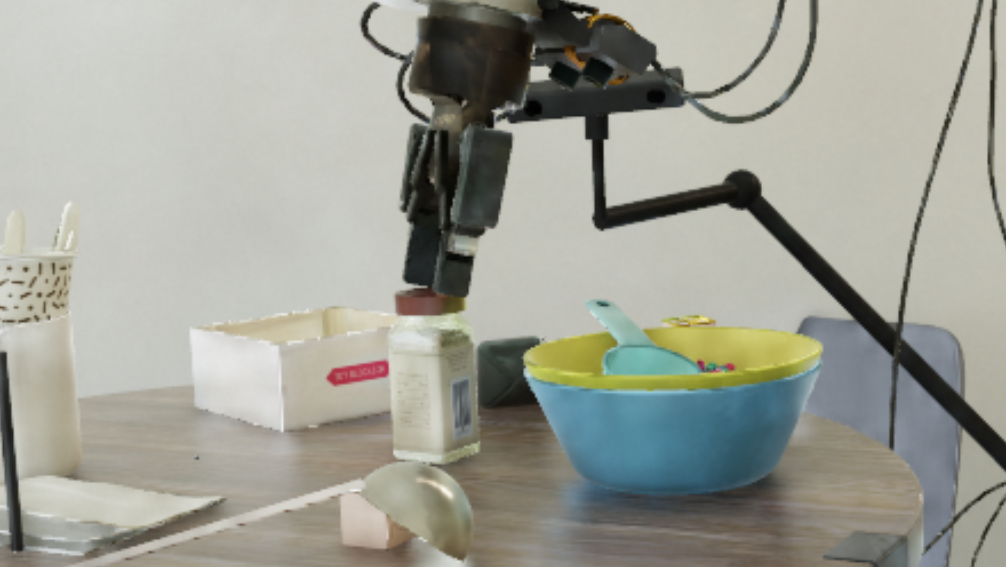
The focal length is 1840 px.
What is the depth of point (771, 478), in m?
1.077
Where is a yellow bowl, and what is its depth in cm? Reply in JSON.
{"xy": [801, 353], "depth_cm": 110.7}
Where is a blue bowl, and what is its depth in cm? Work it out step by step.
Pixel: (723, 449)
Endpoints: (555, 432), (795, 425)
Size in pixels = sqrt((795 - 555)^2 + (432 - 425)^2) = 240 px
Real size ≈ 13.7 cm
Depth = focal length * real size / size in pixels = 1840 * 13.7 / 240 = 105.0 cm
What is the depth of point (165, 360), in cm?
257.4
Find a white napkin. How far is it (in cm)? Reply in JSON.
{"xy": [67, 515], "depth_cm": 99.4}
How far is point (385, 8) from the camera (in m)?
2.633
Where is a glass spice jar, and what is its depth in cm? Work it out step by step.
Pixel: (430, 430)
Endpoints: (430, 315), (437, 463)
Size in pixels = sqrt((437 - 430)^2 + (463 - 315)^2) = 148 px
Real size ≈ 9.3 cm
Depth = focal length * real size / size in pixels = 1840 * 9.3 / 148 = 115.6 cm
